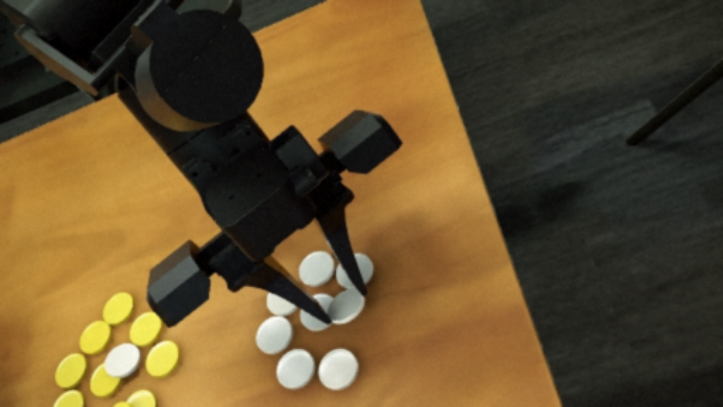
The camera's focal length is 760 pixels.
What's the range from the camera to the white coin near 345,307?
52.0 centimeters
What's the range from the camera to the yellow coin near 164,365?
57.0 centimeters
What's the range from the camera to point 708,151?
134.6 centimeters
